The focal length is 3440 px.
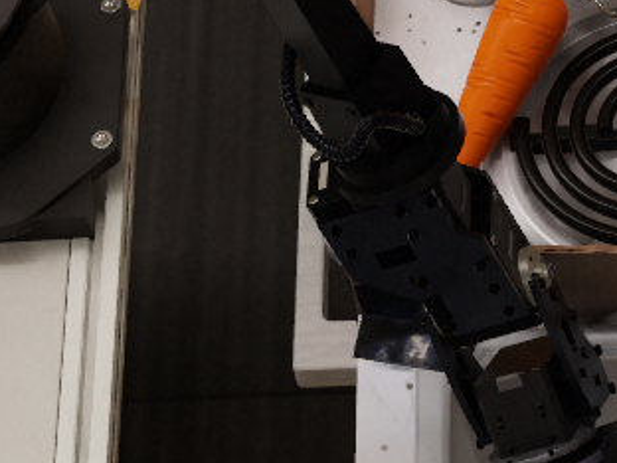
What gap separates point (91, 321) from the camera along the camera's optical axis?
4.366 feet

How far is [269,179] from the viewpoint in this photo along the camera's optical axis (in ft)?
6.67

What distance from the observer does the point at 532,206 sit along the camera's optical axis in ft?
4.33

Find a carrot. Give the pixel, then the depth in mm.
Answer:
(521, 36), 1322 mm

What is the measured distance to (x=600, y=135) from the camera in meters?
1.33

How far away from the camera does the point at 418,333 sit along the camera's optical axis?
4.277 feet

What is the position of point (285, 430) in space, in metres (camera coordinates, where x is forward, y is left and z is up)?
(1.939, 0.013, -0.112)

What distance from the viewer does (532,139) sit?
133.3cm

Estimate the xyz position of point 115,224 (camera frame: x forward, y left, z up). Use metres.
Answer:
(1.346, 0.075, 0.003)

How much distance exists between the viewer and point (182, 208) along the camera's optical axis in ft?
6.66

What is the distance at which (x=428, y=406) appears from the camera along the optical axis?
1.29 metres
